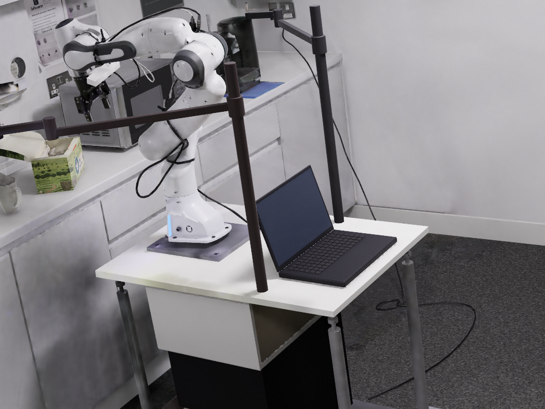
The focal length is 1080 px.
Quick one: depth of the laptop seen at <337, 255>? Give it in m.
Around 3.29m.
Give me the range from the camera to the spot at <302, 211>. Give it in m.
Around 3.37m.
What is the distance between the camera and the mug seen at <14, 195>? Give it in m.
Around 3.63m.
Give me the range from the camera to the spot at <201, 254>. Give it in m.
Around 3.46m.
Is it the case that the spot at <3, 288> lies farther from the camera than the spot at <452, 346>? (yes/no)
No.
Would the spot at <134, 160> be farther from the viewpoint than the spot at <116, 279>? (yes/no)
Yes.
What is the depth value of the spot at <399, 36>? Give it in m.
Around 5.04m.
